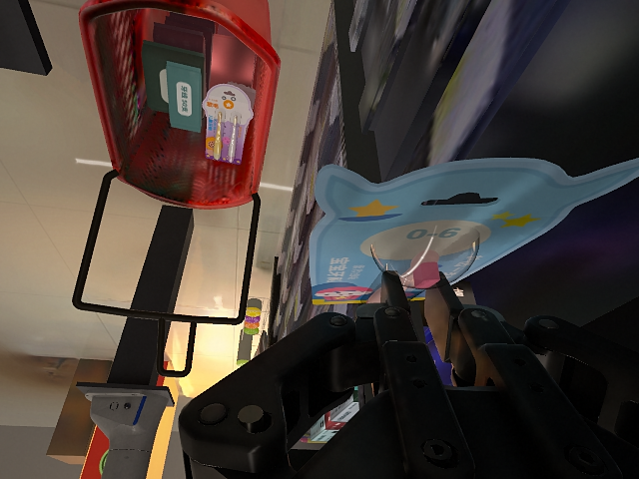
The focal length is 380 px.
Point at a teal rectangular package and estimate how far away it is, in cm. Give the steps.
Position in the image: (184, 117)
Edges: (167, 96), (201, 96)
Size in pixels = 201 − 167 = 34 px
Real size ≈ 7.5 cm
Distance from the camera = focal length × real size / size in pixels = 380 × 7.5 / 34 = 83.8 cm
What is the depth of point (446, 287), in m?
0.146
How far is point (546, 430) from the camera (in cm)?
7.2
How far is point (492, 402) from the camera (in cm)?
8.8
